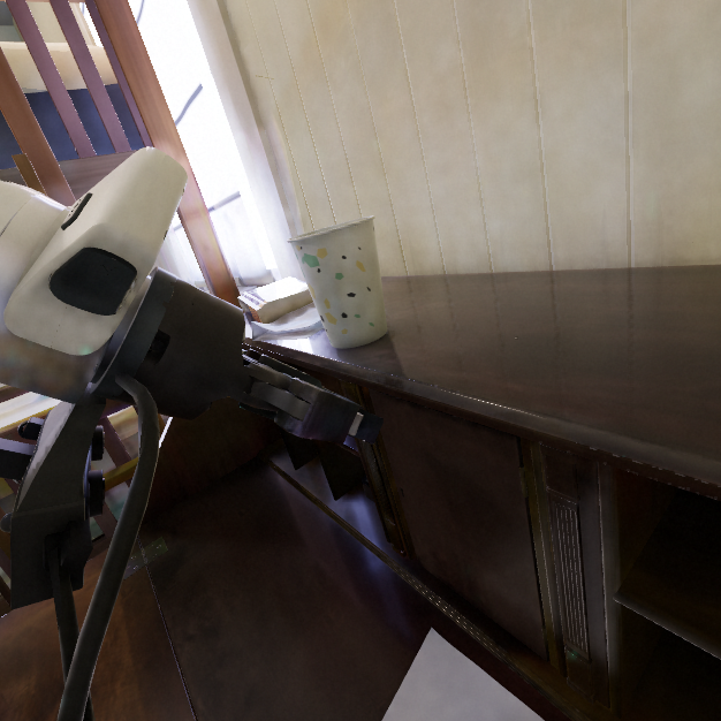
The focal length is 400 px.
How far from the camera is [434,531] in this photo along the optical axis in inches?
14.72

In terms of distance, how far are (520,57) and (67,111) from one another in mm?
1005

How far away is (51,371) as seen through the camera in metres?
0.168

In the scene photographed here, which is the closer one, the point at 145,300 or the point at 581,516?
the point at 145,300

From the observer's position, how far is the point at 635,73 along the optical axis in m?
0.342

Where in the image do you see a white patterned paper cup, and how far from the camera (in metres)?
[357,310], 0.367 metres

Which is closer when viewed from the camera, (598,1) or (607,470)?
(607,470)

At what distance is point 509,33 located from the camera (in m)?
0.402

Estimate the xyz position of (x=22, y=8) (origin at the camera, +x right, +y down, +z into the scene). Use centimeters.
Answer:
(-71.5, -74.5, 83.9)

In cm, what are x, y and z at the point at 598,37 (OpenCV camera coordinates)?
(21.1, -28.7, 35.1)

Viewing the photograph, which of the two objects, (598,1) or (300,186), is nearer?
(598,1)

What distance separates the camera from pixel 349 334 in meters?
0.377

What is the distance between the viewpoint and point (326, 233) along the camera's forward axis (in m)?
0.331

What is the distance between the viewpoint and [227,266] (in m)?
1.156

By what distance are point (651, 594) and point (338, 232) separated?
324 mm

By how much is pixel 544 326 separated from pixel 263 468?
1.804 feet

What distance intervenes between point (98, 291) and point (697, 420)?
25.7cm

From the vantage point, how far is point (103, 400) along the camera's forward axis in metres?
0.197
